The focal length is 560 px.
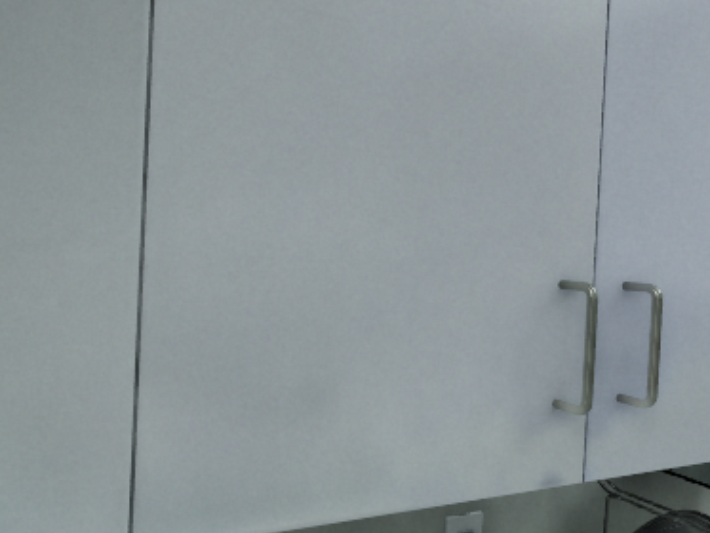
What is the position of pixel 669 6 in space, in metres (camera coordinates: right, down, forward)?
(0.285, -0.242, 0.575)

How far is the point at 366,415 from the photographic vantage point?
41.4 centimetres

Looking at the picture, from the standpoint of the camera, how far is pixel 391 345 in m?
0.42

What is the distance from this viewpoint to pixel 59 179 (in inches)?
11.68

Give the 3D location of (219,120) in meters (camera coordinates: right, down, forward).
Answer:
(-0.088, -0.093, 0.347)

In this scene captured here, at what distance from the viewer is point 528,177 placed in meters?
0.49

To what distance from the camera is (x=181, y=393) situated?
34.0 cm

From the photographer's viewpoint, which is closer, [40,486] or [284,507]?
[40,486]

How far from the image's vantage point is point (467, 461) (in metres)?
0.47

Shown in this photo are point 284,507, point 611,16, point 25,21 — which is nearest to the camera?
point 25,21

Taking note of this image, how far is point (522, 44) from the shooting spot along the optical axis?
1.576 feet

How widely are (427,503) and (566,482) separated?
15.0 centimetres

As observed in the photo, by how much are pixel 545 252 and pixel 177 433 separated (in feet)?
1.10

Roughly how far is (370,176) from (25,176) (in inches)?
8.99

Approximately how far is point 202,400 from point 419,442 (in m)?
0.18

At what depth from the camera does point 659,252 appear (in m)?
0.58

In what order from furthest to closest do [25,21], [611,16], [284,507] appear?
[611,16] > [284,507] > [25,21]

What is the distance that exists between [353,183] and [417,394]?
6.59 inches

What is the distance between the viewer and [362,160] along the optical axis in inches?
15.91

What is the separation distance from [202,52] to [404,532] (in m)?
0.75

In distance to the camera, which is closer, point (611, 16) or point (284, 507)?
point (284, 507)

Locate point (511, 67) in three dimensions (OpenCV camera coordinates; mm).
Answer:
(121, -160, 475)
